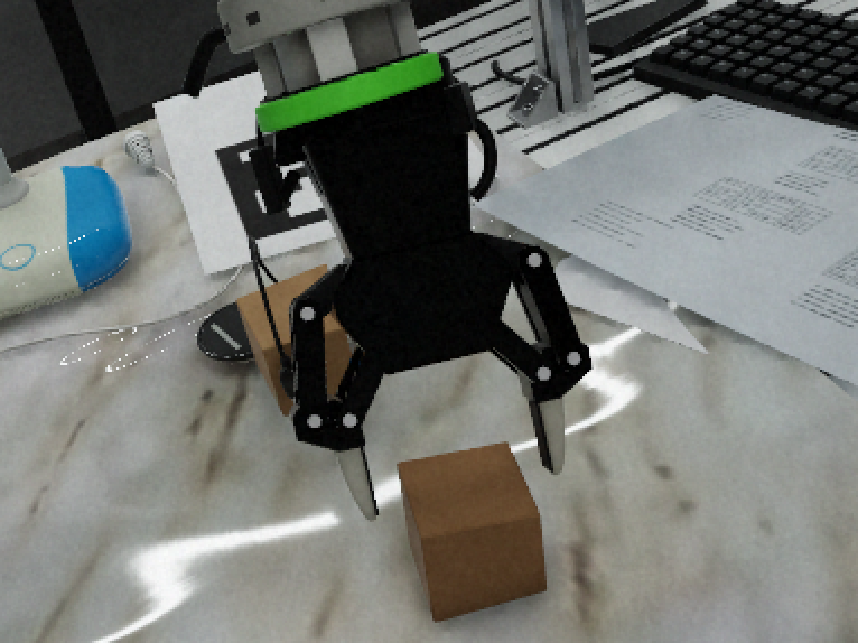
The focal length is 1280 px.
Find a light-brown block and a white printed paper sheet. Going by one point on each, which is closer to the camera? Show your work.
Light-brown block: at (455, 505), depth: about 59.0 cm
White printed paper sheet: at (684, 202), depth: about 81.3 cm
Compare the depths: 59.0 < 81.3
Closer to the camera: light-brown block
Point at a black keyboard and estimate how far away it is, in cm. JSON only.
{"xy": [742, 61], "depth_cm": 93.7}
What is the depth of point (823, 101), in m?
0.866
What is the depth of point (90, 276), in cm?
91.5
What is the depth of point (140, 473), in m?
0.750
